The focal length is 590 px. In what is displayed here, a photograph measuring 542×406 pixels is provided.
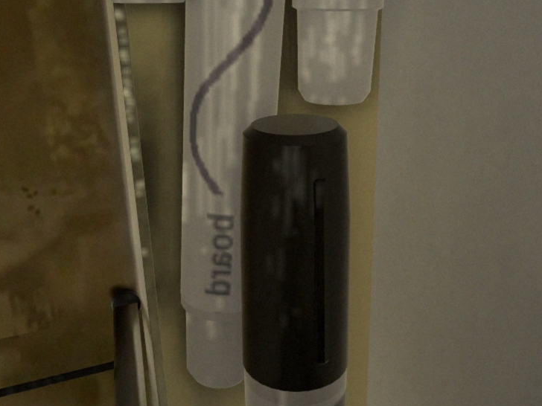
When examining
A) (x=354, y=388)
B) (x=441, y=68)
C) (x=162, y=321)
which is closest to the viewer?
(x=441, y=68)

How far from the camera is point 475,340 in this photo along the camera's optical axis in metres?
0.114

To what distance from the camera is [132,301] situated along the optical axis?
0.999 m

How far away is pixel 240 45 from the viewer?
0.101 meters

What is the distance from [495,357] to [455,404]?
0.066 ft

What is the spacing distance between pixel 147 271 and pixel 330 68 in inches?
2.24

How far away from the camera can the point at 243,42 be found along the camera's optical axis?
0.101 m

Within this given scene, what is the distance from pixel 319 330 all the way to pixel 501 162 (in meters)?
0.043

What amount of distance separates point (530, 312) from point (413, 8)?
0.062 metres

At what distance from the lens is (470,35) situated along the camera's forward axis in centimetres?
10.3

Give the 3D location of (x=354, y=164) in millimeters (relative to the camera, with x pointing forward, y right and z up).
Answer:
(138, 19, 9)

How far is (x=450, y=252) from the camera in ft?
0.386

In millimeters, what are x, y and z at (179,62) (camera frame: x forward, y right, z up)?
(115, -18, 28)

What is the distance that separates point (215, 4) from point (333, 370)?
0.208ft

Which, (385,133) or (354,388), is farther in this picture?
(354,388)

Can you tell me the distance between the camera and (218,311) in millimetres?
117

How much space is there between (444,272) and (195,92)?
61 mm

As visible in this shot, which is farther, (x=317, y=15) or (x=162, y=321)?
(x=162, y=321)

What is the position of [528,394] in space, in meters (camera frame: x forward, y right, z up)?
(0.102, 0.045, -0.033)

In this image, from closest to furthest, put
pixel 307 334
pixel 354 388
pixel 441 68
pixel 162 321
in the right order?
pixel 307 334
pixel 441 68
pixel 162 321
pixel 354 388

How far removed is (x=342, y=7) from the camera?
0.348 feet

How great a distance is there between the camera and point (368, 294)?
152mm
